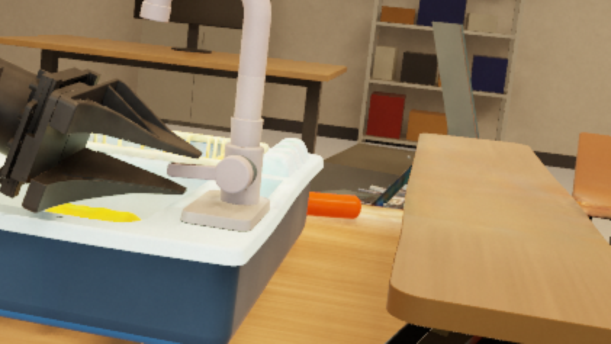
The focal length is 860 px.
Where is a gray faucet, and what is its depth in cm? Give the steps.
Location: (244, 215)
Edges: (187, 205), (265, 216)
Span in pixels = sqrt((265 - 187)**2 + (216 - 205)**2) = 79 px
Physical span ~ 5.6 cm
Distance from the camera = focal length * physical span / span in pixels = 860 * 5.6 / 79 = 61.0 cm
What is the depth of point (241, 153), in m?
0.594
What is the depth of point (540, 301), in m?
0.437
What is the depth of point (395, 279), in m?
0.450
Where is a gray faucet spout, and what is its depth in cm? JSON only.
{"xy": [247, 135], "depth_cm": 59.5}
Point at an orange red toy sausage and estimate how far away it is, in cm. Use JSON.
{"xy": [324, 206], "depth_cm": 95.6}
